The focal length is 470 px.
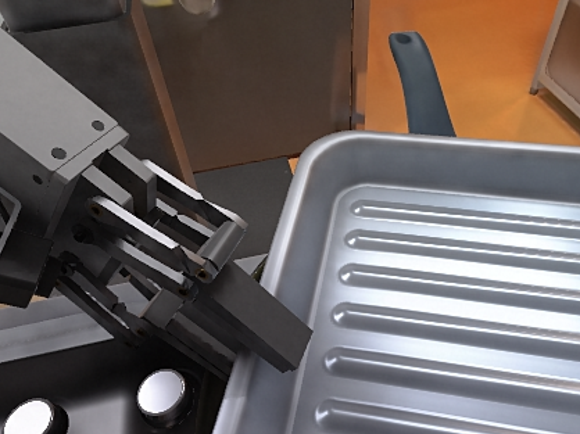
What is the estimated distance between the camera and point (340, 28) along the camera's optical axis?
60.34 inches

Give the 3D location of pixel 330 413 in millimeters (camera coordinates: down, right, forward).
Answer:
(99, 22, 238)

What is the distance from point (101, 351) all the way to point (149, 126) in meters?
0.296

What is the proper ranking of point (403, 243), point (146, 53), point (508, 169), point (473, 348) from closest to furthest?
point (473, 348), point (403, 243), point (508, 169), point (146, 53)

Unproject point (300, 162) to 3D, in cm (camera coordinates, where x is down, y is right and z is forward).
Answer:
(-3.8, 0.9, 33.2)

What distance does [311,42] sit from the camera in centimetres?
154.9

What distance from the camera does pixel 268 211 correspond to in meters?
1.115

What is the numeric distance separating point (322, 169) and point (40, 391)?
0.333 meters

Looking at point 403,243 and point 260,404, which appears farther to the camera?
point 403,243

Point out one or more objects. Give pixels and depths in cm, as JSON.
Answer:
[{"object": "stove knob", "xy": [32, 424], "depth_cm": 40.0}]

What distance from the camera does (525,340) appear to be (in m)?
0.255

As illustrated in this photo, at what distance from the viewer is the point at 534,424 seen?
0.228 meters

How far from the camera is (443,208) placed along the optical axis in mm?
331

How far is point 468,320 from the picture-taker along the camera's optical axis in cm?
26.8

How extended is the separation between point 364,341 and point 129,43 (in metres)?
0.449

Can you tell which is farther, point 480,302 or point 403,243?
point 403,243

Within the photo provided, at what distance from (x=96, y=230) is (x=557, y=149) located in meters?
0.298

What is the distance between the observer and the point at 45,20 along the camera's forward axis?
0.520 metres
